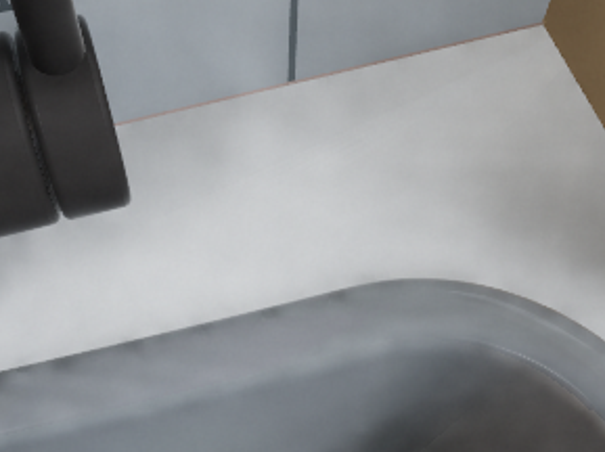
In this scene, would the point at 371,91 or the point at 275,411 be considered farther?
the point at 371,91

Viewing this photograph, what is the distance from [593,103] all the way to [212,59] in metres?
0.075

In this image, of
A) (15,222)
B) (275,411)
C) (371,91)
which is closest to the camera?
(15,222)

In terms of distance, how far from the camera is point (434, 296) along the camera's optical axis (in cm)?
15.8

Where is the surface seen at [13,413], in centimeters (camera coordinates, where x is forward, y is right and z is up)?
(14.5, -4.7, -3.0)

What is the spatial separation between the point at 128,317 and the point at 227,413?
0.079 feet

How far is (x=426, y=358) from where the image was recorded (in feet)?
0.525

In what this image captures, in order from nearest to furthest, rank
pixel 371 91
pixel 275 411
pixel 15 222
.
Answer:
pixel 15 222 → pixel 275 411 → pixel 371 91

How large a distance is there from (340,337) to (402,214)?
3.1 cm

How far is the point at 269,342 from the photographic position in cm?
15.3

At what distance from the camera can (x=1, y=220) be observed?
0.126 m

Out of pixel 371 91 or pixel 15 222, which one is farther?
pixel 371 91

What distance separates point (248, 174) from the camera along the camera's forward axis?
0.579ft

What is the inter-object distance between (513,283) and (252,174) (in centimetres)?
5.2

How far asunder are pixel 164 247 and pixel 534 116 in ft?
0.255

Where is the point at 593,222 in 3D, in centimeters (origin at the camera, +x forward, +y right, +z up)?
(17.4, 5.3, 0.0)

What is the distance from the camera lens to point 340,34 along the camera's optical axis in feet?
0.592

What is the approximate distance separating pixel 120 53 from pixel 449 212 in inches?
2.64

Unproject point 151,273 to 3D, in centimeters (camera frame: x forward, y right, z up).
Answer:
(16.5, -2.7, -0.9)

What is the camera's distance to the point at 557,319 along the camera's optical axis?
0.516ft

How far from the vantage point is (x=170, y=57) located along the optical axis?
17.0 centimetres

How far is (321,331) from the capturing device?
0.506 feet
